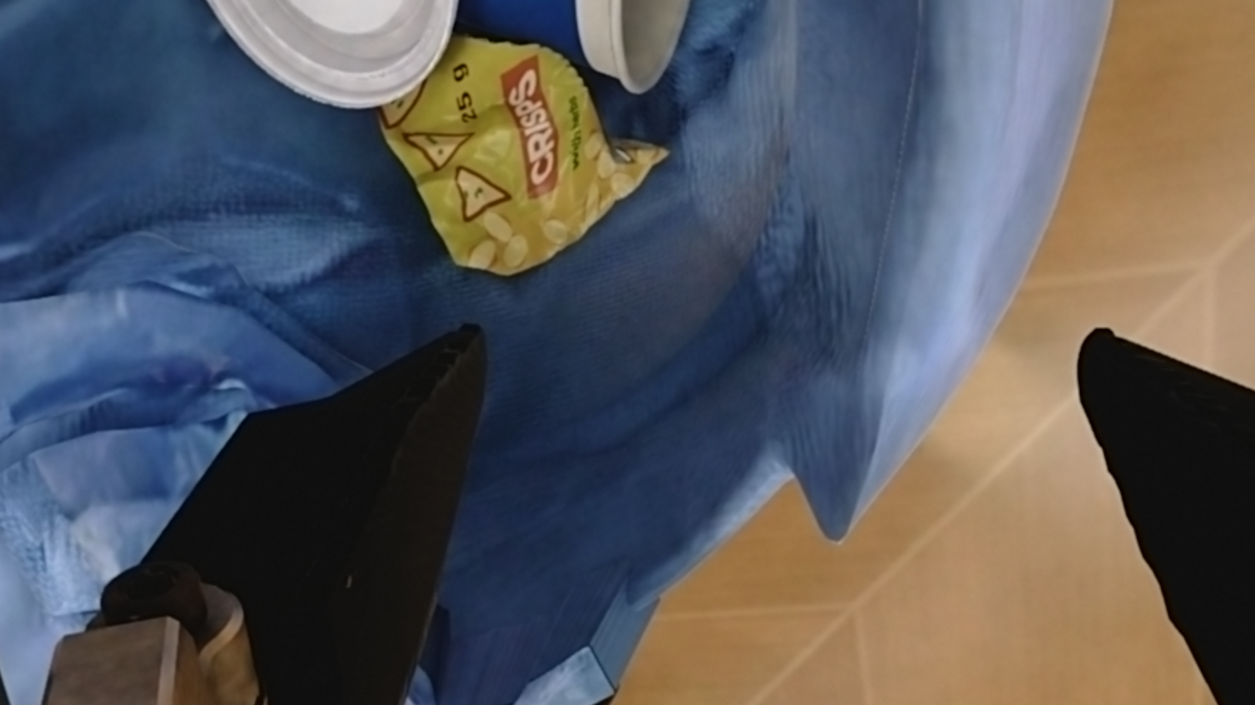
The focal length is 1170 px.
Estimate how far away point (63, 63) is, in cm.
29.7
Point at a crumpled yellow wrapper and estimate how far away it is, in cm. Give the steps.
Pixel: (514, 202)
Edge pixels: (431, 219), (578, 76)
Span in pixels = sqrt((578 - 431)**2 + (219 - 76)**2) = 205 px
Real span ~ 6.1 cm
Depth = focal length * real span / span in pixels = 1170 * 6.1 / 205 = 34.8 cm
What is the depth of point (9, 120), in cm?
28.0
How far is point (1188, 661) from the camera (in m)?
0.489
